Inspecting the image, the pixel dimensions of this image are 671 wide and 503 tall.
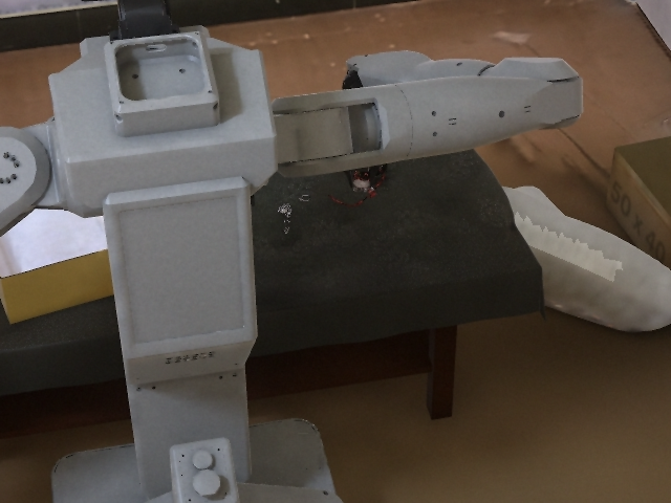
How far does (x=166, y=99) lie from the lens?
1.75 m

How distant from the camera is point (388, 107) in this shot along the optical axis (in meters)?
2.09

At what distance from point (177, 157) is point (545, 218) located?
5.112ft

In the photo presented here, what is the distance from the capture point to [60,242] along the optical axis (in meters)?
2.83

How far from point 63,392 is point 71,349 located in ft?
1.02

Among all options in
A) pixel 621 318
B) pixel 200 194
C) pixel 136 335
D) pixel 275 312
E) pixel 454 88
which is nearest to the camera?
pixel 200 194

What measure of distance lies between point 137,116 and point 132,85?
86 millimetres

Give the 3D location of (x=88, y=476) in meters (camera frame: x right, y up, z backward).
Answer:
(-0.449, -0.409, -2.644)

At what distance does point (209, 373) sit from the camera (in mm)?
2259

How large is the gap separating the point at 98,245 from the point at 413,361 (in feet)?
2.24

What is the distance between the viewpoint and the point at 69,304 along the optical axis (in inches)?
105.92

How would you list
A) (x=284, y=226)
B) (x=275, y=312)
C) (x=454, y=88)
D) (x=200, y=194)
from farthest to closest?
(x=284, y=226) > (x=275, y=312) > (x=454, y=88) > (x=200, y=194)

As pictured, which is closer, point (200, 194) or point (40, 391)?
point (200, 194)

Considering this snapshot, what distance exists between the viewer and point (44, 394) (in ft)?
9.56

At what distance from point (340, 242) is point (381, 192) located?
0.18 m

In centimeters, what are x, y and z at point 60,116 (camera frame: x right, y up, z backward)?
(-34.1, 16.7, -179.9)

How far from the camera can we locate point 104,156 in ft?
5.79

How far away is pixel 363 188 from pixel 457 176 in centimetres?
33.1

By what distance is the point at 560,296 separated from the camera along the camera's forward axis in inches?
126.86

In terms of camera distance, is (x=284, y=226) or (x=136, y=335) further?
(x=284, y=226)

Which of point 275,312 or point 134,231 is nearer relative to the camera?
point 134,231

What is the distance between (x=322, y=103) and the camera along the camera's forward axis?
204.4 cm

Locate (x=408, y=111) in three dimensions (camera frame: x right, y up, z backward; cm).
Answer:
(10.5, 20.2, -209.8)
